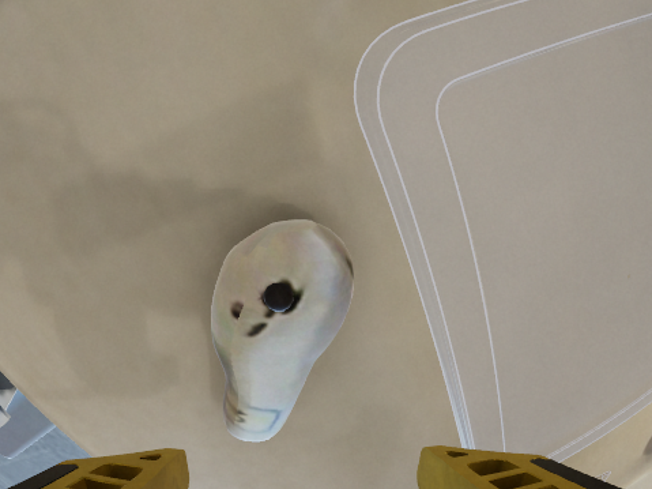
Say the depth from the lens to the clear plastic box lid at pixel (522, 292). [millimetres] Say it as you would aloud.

Two hundred twenty-five millimetres.

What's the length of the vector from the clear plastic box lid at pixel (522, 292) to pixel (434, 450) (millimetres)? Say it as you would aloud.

One hundred forty-seven millimetres.

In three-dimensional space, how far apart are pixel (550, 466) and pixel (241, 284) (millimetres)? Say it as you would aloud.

One hundred twenty-three millimetres.

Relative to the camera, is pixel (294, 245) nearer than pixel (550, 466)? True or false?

False.

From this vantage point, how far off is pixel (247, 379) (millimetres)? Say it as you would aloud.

One hundred eighty-two millimetres.

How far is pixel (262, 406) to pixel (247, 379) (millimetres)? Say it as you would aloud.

Twenty-one millimetres.

